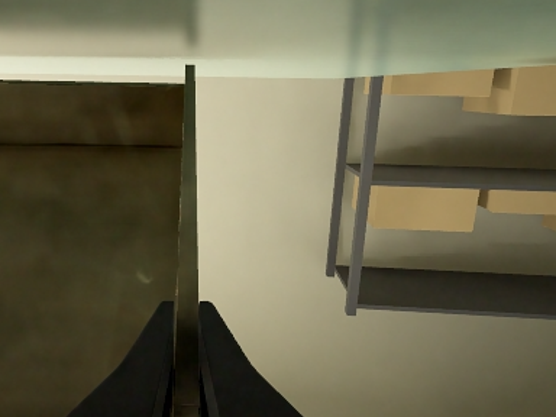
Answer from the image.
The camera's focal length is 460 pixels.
| 3D dist the surface at (241, 356) to the surface at (91, 243) | 16.0 centimetres |
| 3D dist the surface at (536, 86) to the surface at (74, 194) | 190.9 centimetres |
| 3D dist the surface at (520, 74) to the surface at (132, 23) | 192.5 centimetres |
| further back: the surface at (536, 86) or the surface at (132, 23) | the surface at (536, 86) |
